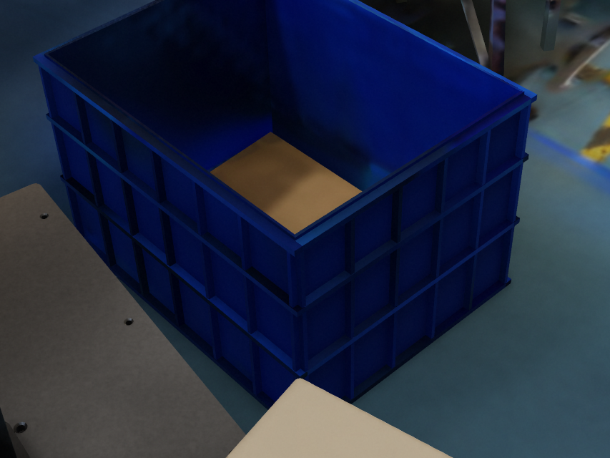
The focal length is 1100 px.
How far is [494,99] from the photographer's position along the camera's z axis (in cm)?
149.2

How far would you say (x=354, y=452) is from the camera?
2.787 ft

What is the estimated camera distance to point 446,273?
4.998 ft

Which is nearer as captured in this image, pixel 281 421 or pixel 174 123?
pixel 281 421

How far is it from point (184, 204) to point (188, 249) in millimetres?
85

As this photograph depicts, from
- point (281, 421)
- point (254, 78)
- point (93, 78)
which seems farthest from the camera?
point (254, 78)

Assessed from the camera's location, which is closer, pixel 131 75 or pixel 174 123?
pixel 131 75

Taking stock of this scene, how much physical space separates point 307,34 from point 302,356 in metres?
0.597

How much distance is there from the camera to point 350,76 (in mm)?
1714

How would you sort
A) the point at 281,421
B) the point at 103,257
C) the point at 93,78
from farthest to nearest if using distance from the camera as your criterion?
the point at 103,257 > the point at 93,78 > the point at 281,421

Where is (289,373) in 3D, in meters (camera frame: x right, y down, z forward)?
(-0.021, 0.188, 1.436)

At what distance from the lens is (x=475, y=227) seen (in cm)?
152.4

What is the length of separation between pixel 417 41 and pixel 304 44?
26.7cm

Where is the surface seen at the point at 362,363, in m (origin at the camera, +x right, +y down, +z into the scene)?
(0.079, 0.185, 1.512)

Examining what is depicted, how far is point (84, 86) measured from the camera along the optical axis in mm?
1491

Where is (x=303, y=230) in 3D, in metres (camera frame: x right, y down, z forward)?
(-0.002, 0.001, 1.259)

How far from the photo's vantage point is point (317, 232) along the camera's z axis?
1263 mm

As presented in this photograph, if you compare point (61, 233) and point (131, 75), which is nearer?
point (61, 233)

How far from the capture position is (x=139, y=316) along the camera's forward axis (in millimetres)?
1102

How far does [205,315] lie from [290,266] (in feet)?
1.060

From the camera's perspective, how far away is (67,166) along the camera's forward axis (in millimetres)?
1675

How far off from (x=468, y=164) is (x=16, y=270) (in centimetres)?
60.4

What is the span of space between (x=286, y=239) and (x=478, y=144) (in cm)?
32.7
